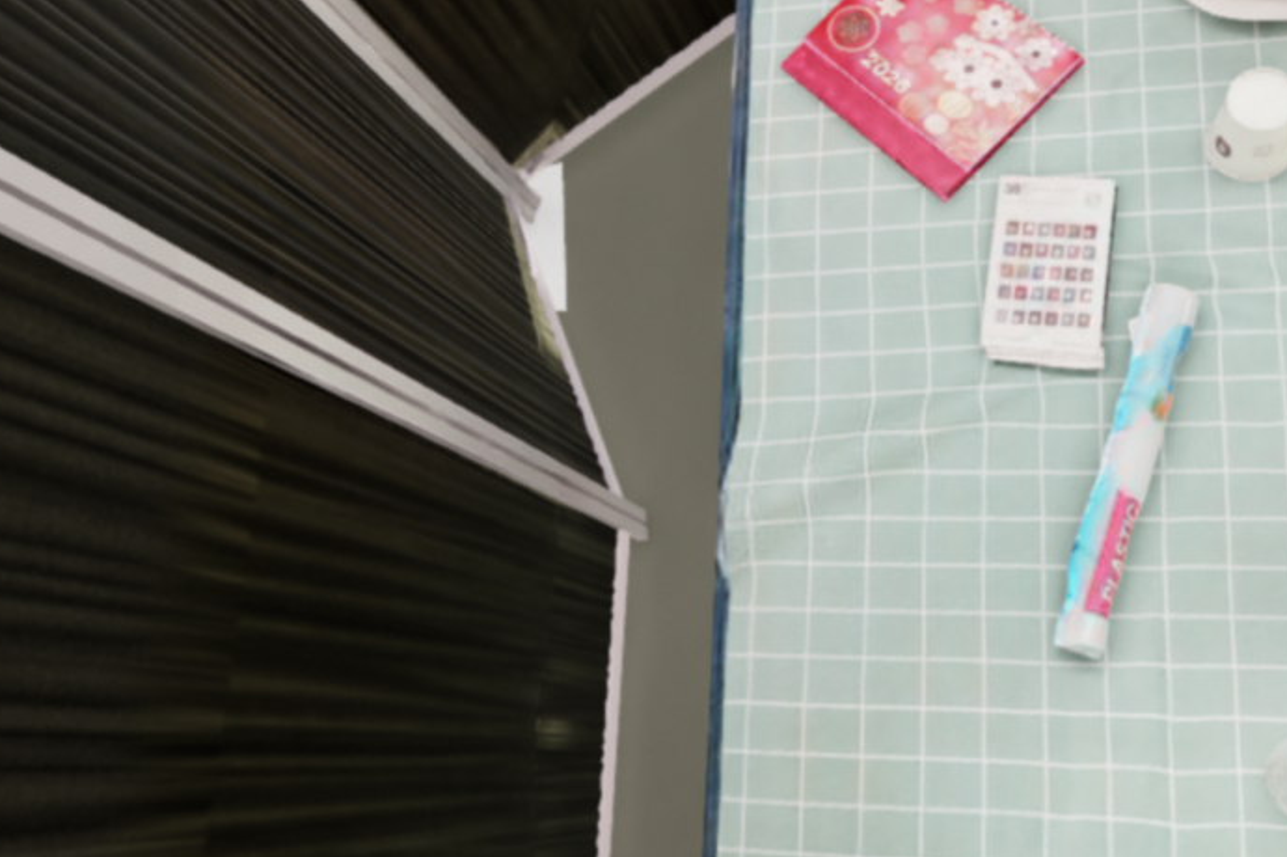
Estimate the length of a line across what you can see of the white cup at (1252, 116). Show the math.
Actual size ≈ 9.3 cm
Edge pixels: (1250, 180), (1254, 68)
Apparent size = √((1254 − 1250)² + (180 − 68)²) = 112 px
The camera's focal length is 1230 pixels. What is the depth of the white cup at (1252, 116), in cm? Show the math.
Distance from the camera = focal length × actual size / apparent size = 1230 × 9.3 / 112 = 102.1 cm
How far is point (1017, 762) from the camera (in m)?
0.954
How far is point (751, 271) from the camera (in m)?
1.114
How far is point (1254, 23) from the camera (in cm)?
107.1
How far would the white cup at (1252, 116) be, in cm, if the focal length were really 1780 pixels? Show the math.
Distance from the camera = focal length × actual size / apparent size = 1780 × 9.3 / 112 = 147.8 cm
